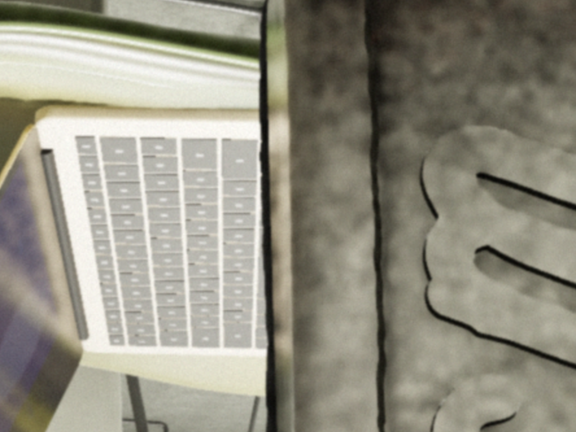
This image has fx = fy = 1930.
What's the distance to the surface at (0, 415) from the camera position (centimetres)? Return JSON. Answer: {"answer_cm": 100.7}
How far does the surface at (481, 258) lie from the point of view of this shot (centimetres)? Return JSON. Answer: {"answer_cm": 16.4}
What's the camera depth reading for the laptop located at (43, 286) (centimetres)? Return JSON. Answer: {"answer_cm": 99.0}
